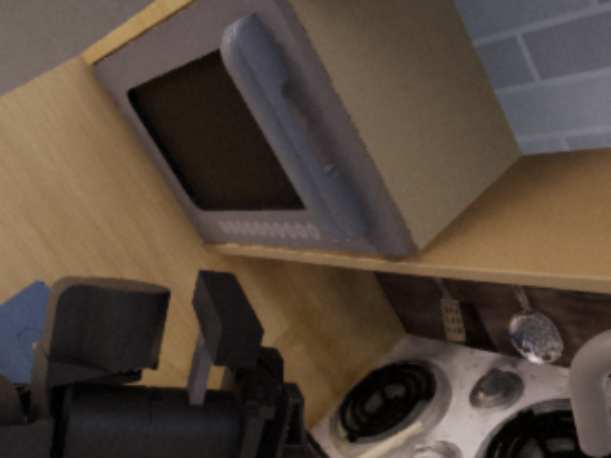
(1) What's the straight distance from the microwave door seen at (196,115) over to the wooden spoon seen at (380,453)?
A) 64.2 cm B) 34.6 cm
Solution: B
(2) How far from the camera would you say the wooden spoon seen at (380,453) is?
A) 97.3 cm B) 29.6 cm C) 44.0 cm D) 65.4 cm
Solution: D
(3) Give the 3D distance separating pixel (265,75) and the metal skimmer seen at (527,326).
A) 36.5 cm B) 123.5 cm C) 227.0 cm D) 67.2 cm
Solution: A
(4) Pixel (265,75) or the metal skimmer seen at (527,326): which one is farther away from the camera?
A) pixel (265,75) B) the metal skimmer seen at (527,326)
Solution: B
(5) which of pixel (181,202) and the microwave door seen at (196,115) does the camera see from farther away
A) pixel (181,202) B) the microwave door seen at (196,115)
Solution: A
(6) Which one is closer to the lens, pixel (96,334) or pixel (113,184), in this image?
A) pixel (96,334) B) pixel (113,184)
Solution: A
